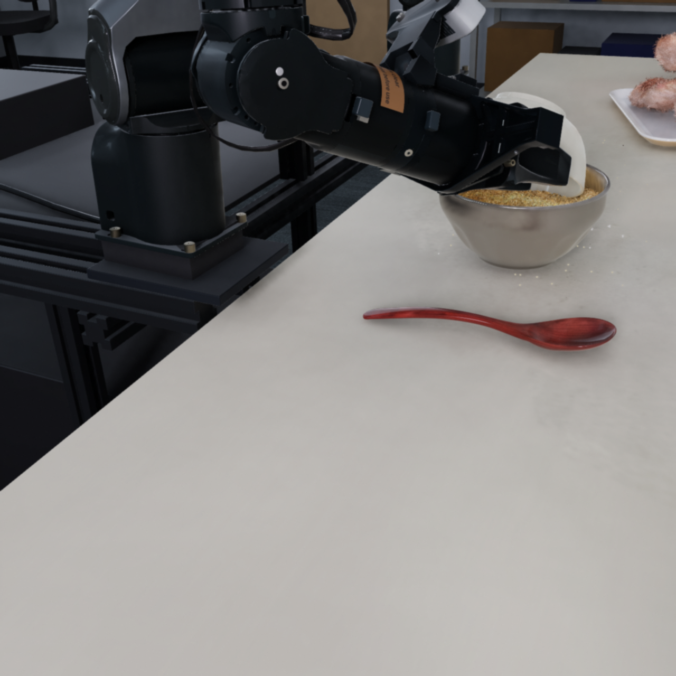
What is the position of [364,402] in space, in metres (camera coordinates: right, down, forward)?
(0.017, 0.041, 0.513)

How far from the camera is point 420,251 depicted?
28.18 inches

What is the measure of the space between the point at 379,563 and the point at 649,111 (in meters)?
0.898

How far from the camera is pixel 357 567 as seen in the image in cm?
39.0

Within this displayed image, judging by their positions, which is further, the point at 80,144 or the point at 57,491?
the point at 80,144

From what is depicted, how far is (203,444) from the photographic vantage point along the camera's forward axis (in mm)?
480

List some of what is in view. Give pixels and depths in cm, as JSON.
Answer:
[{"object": "red-brown spoon", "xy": [599, 335], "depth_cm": 55.0}, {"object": "grey bowl", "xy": [560, 232], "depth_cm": 62.5}, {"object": "brown teddy bear", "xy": [645, 96], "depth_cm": 105.9}]

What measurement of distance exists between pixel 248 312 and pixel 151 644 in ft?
1.019

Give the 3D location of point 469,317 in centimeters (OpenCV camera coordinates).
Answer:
(9.3, -1.5, 57.5)

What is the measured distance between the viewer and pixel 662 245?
27.92 inches

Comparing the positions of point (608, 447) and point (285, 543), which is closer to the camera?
point (285, 543)

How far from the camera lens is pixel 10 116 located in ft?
3.355

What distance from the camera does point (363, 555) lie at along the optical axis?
0.397 meters

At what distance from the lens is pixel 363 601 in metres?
0.371

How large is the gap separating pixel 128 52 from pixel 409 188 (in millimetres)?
384

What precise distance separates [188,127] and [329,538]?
1.046 feet

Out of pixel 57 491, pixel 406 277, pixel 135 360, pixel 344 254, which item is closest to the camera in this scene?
pixel 57 491

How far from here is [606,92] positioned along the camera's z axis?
1.200 meters
